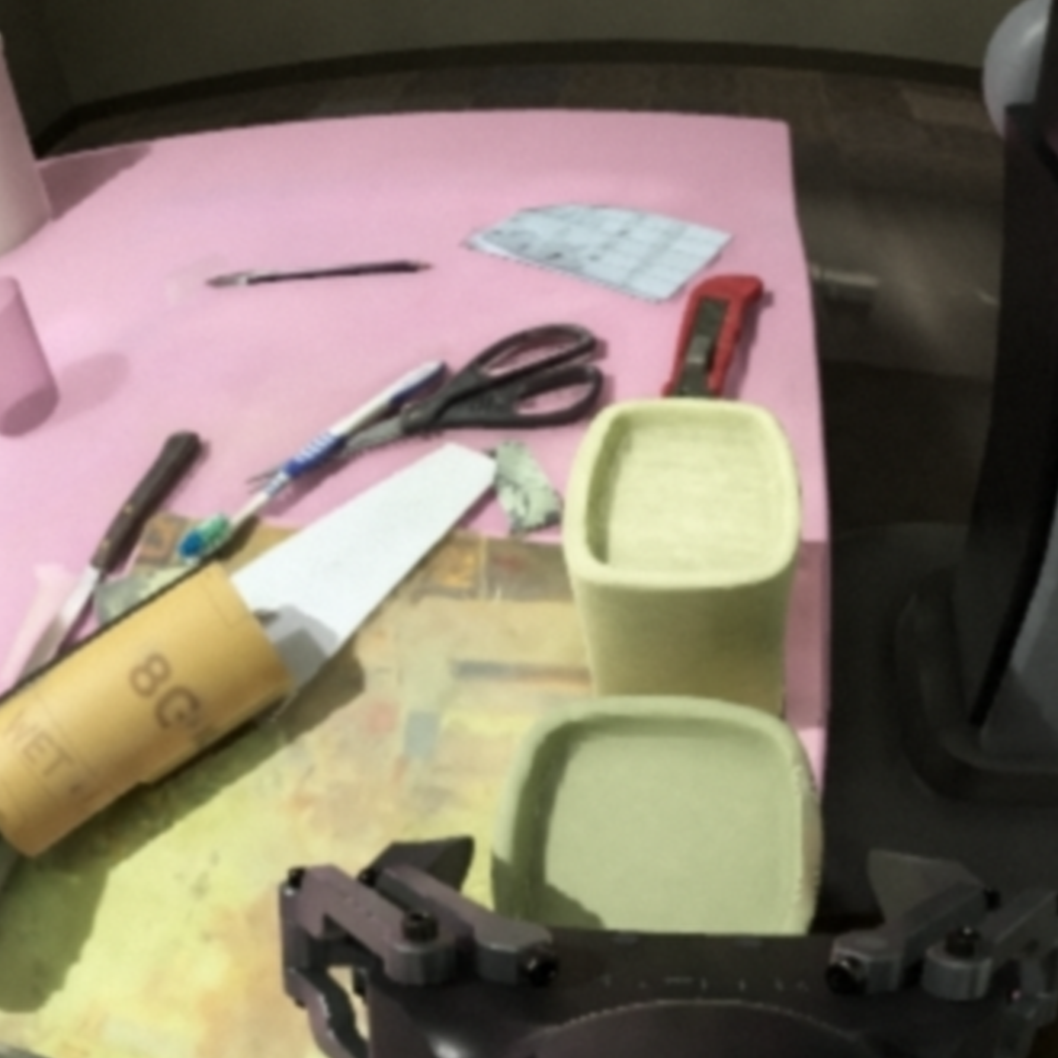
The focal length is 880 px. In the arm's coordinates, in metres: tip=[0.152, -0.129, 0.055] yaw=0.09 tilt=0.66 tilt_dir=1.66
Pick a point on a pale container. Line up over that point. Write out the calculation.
Pale container: pixel (710, 556)
Where the gripper would land: (670, 851)
Gap right in the picture: about 0.010 m
Gap up in the picture: about 0.096 m
Picture right, in the arm's axes = (cos(yaw), sin(yaw)) = (cos(0.09), sin(0.09)) = (0.996, 0.090)
Picture up, in the arm's axes = (-sin(yaw), cos(yaw)) = (-0.090, 0.996)
Move = gap right * picture right + gap up * picture up = 0.010 * (0.996, 0.090) + 0.096 * (-0.090, 0.996) = (0.001, 0.097) m
Target = tip + move = (0.152, -0.129) + (0.001, 0.097) = (0.153, -0.032) m
Length of the move = sqrt(0.001^2 + 0.097^2) = 0.097 m
Lined up to begin with (within 0.02 m)? 0.097 >= 0.02, so no
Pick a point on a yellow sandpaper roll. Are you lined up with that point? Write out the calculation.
Yellow sandpaper roll: pixel (145, 710)
Where the gripper would land: (670, 851)
Gap right in the picture: about -0.192 m
Gap up in the picture: about 0.045 m
Picture right, in the arm's axes = (cos(yaw), sin(yaw)) = (cos(0.09), sin(0.09)) = (0.996, 0.090)
Picture up, in the arm's axes = (-sin(yaw), cos(yaw)) = (-0.090, 0.996)
Move = gap right * picture right + gap up * picture up = -0.192 * (0.996, 0.090) + 0.045 * (-0.090, 0.996) = (-0.195, 0.028) m
Target = tip + move = (0.152, -0.129) + (-0.195, 0.028) = (-0.043, -0.101) m
Length of the move = sqrt((-0.195)^2 + 0.028^2) = 0.197 m
Lined up (within 0.02 m)? 0.197 >= 0.02, so no
